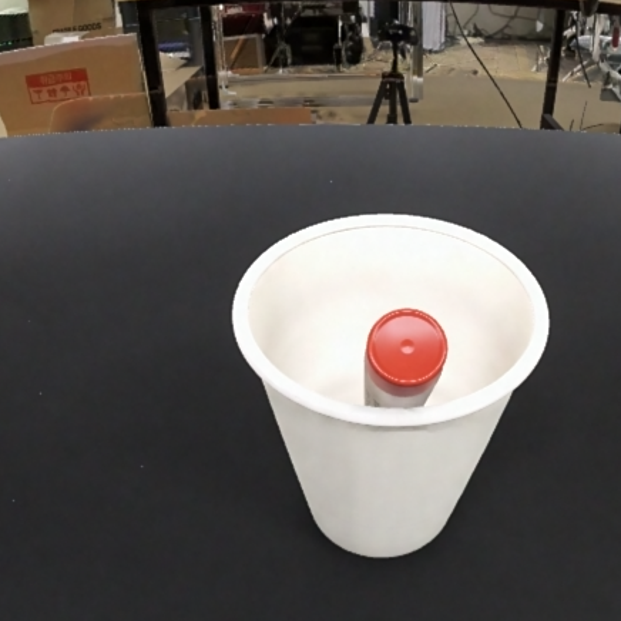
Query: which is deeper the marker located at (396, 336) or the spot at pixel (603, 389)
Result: The spot at pixel (603, 389).
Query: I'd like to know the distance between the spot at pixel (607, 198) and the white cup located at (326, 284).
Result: About 32.4 cm.
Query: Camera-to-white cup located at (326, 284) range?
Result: About 19.5 cm.
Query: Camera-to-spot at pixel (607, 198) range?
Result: About 40.1 cm.
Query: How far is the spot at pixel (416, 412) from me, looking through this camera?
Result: About 12.1 cm.
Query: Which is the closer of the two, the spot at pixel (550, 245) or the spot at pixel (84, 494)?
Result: The spot at pixel (84, 494).
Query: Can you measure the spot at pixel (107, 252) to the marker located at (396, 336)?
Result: About 31.5 cm.
